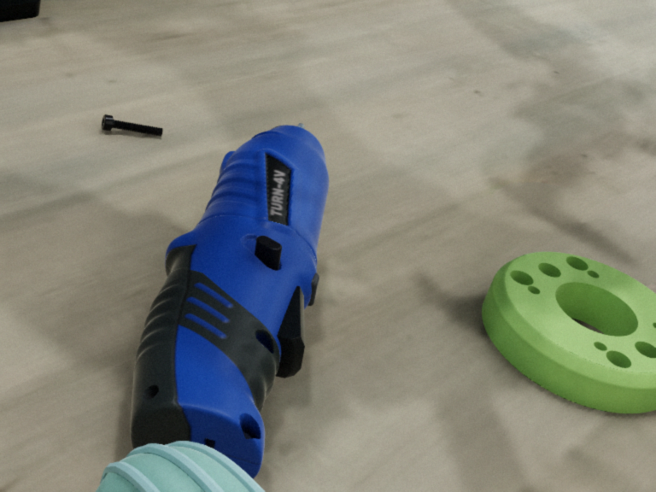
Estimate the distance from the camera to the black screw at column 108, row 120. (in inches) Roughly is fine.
20 inches
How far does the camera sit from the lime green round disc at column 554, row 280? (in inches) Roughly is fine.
19 inches
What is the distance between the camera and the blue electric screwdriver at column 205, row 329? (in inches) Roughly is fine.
14 inches
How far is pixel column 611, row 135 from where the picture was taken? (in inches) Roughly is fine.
27 inches
